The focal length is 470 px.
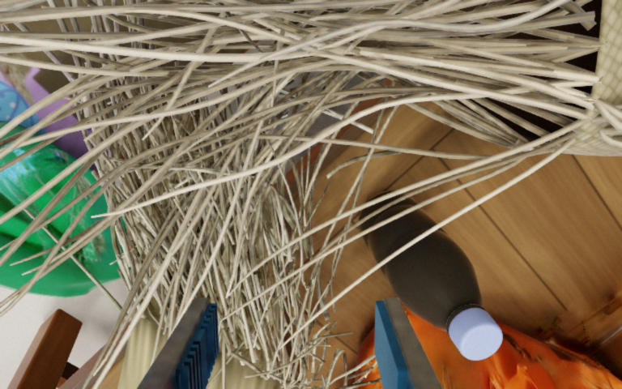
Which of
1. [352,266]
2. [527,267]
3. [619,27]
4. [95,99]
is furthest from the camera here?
[527,267]

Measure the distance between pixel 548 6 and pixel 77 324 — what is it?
1020 mm

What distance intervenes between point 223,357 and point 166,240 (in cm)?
13.0

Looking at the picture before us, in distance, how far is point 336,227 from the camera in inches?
20.21

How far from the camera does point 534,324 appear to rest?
624mm

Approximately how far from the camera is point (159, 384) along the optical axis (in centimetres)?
12.6

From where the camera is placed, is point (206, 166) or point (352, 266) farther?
point (352, 266)

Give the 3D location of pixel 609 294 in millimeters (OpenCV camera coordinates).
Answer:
(398, 133, 628)

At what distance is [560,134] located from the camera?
246 millimetres

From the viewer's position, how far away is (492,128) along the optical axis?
0.967 ft

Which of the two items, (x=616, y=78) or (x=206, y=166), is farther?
(x=206, y=166)

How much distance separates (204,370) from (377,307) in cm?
6.5

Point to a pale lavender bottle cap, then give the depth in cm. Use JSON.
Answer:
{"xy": [475, 344], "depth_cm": 32.9}

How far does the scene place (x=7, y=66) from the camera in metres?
0.771

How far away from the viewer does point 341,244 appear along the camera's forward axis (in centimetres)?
36.3

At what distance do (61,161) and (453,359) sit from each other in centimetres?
50.2

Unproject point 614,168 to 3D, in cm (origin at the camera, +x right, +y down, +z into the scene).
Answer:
(35.5, -3.0, 55.0)

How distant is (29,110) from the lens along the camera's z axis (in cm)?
29.3
